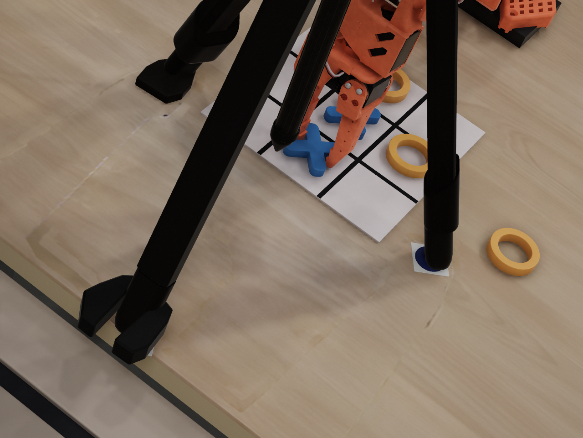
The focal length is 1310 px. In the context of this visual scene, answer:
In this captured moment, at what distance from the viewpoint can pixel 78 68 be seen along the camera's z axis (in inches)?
40.70

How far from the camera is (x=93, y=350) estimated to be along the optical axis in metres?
0.91

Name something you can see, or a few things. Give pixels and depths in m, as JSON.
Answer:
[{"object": "orange circle", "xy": [406, 138], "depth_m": 1.069}]

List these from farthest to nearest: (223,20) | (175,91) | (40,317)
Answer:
(175,91) > (223,20) > (40,317)

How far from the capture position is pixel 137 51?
1.06 m

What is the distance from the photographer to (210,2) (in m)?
0.96

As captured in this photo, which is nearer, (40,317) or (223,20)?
(40,317)

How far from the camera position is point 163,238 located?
2.738 feet

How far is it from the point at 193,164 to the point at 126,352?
0.13m

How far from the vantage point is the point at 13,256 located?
35.92 inches

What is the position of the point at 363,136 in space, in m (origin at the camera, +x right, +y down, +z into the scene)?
(0.059, -0.067, 1.064)

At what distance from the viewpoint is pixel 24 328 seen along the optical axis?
0.90m

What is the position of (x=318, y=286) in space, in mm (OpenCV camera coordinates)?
(20, 49, 958)

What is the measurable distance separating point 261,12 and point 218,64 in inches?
13.11

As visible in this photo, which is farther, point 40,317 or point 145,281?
point 40,317

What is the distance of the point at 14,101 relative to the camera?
993mm

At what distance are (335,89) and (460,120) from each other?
17.7 cm

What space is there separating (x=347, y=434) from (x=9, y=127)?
340mm
